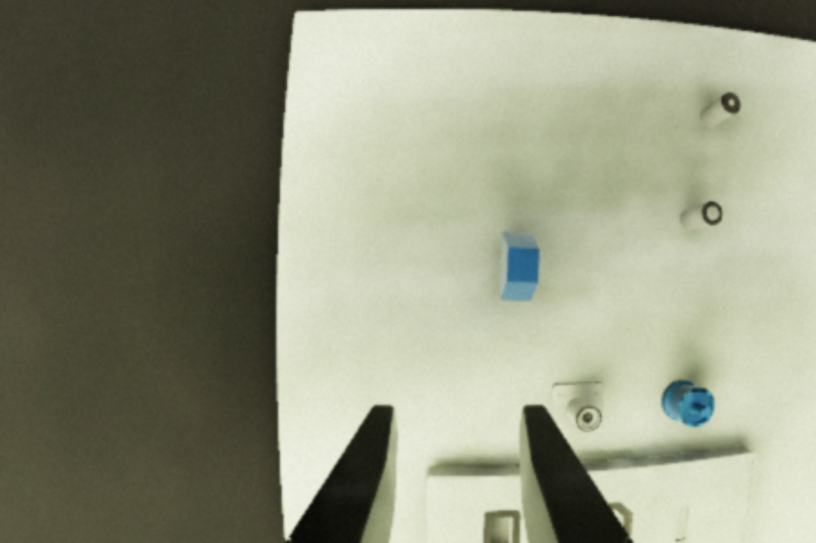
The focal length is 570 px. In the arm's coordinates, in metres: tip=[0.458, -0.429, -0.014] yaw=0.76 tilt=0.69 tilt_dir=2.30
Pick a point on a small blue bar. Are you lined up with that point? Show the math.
Small blue bar: pixel (524, 282)
Going straight down, the gripper lands at: (452, 364)
Offset right in the image ≈ 0.021 m
Offset up in the image ≈ 0.027 m
Image right, in the arm's axes = (cos(yaw), sin(yaw)) = (cos(0.76), sin(0.76)) = (0.725, 0.689)
Image up, in the arm's axes = (-sin(yaw), cos(yaw)) = (-0.689, 0.725)
Move = offset right × image right + offset up × image up = 0.021 × (0.725, 0.689) + 0.027 × (-0.689, 0.725) = (-0.003, 0.034) m
Target = tip + move = (0.458, -0.429) + (-0.003, 0.034) = (0.455, -0.395) m
Length of the move = √((-0.003)² + 0.034²) = 0.034 m
Lined up (within 0.02 m)? 0.034 ≥ 0.02, so no
